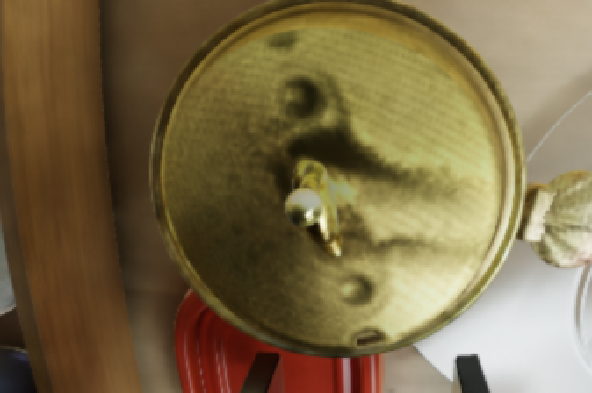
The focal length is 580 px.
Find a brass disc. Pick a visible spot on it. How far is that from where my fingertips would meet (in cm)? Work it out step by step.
Where the fingertips would meet: at (368, 377), depth ≈ 17.1 cm
Brass disc: at (290, 157), depth ≈ 9.5 cm
Ahead = object depth - fingertip depth = 9.5 - 17.1 = -7.6 cm
Right of the fingertips ≈ -1.1 cm
Down from the fingertips ≈ -6.2 cm
Straight-line distance = sqrt(ahead^2 + right^2 + down^2) = sqrt((-7.6)^2 + (-1.1)^2 + (-6.2)^2) = 9.9 cm
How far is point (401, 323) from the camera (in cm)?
10.3
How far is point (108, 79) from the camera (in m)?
0.169
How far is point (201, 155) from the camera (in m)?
0.098
